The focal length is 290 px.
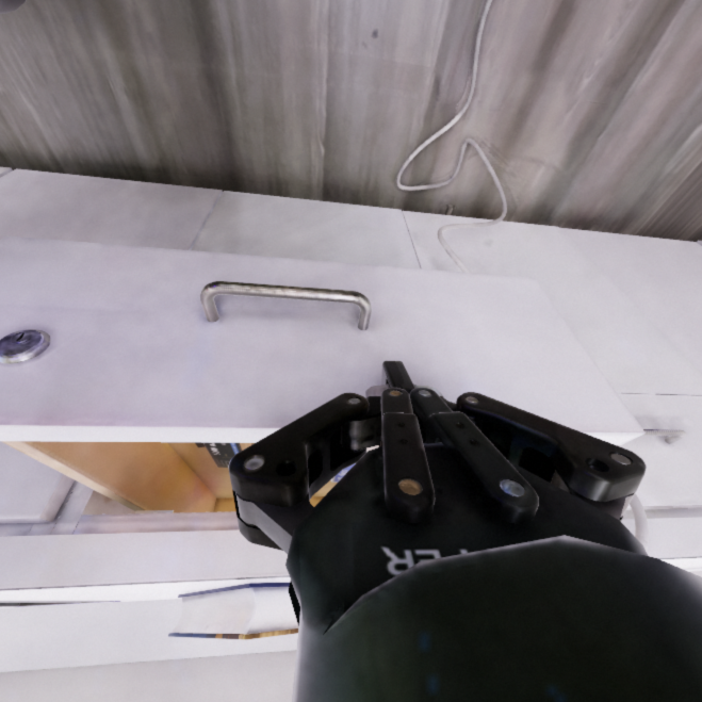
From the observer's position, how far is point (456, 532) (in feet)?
0.218

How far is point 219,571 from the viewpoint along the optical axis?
0.249m

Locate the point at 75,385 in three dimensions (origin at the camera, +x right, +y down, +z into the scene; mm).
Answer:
(-145, 19, 155)

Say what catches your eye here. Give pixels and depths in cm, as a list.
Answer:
- book (273, 600): 28.5 cm

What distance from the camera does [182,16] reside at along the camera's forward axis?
59.7 centimetres

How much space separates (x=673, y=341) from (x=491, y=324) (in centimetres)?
59.1

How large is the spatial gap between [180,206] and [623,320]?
36.95 inches

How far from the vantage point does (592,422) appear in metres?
0.177

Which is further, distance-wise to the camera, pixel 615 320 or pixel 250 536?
pixel 615 320

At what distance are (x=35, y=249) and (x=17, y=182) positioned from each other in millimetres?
688

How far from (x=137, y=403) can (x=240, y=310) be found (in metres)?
0.084

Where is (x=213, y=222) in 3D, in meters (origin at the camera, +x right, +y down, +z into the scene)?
(-0.287, -0.265, 0.630)

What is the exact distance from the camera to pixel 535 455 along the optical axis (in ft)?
0.370

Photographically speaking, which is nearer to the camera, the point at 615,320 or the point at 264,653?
the point at 615,320

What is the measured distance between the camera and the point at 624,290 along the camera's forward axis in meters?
0.651

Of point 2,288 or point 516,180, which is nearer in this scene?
point 2,288

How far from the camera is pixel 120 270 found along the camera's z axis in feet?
0.720

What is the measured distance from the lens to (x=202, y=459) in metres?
0.443
